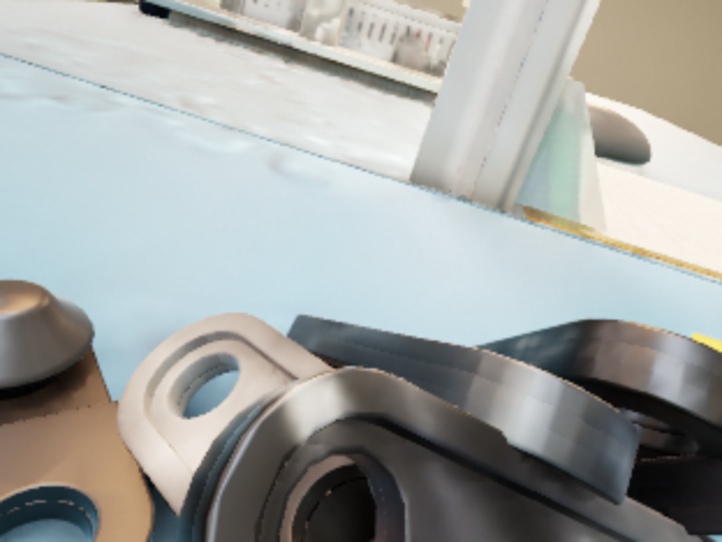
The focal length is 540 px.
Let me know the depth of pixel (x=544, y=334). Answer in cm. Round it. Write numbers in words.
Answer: six centimetres
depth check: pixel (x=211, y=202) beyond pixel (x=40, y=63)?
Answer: no
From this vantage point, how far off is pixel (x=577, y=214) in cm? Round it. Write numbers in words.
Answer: twenty centimetres
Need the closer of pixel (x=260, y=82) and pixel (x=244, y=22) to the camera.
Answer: pixel (x=260, y=82)
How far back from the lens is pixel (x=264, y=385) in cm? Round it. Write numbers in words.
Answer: seven centimetres
